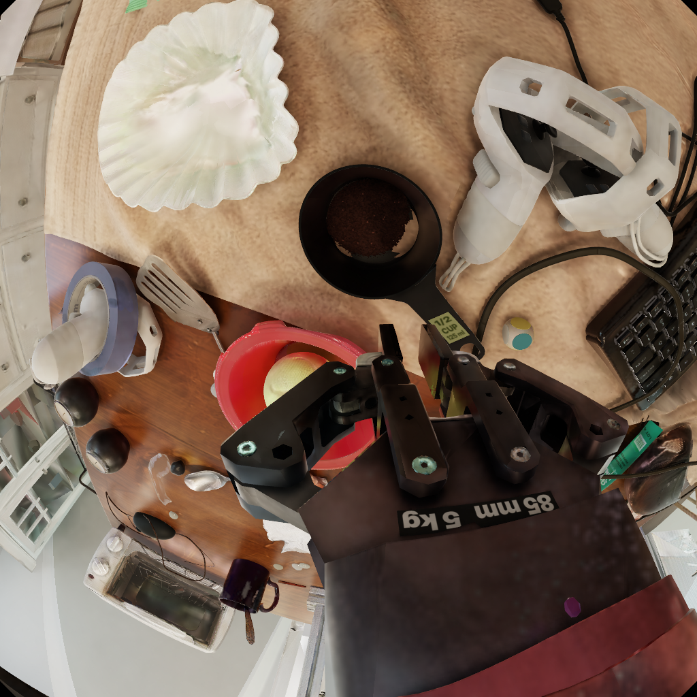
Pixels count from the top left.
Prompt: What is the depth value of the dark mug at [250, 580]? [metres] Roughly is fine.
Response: 0.51m

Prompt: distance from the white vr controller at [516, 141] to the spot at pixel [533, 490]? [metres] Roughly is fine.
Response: 0.16m

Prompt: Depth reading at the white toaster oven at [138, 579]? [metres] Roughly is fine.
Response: 0.53m

